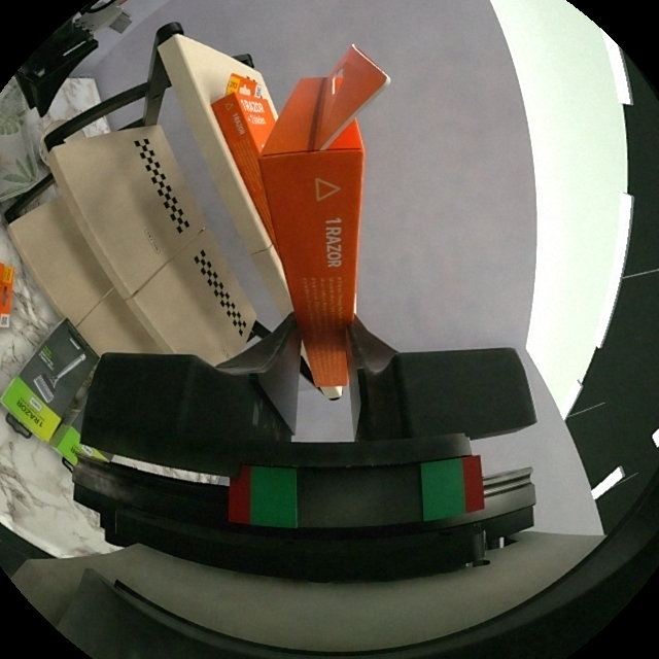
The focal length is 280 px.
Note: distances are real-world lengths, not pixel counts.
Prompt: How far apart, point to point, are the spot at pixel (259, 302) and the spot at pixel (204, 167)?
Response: I'd say 0.369 m.

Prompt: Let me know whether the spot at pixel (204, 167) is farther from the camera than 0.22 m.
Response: Yes

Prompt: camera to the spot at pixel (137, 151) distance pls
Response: 0.299 m.

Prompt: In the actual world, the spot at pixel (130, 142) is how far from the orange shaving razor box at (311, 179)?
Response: Approximately 0.449 m.

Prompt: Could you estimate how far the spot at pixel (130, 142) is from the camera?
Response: Around 0.282 m.

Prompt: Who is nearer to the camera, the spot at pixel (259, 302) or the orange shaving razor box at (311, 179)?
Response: The orange shaving razor box at (311, 179) is closer.

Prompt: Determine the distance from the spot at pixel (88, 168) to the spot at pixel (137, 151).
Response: They're about 0.111 m apart.

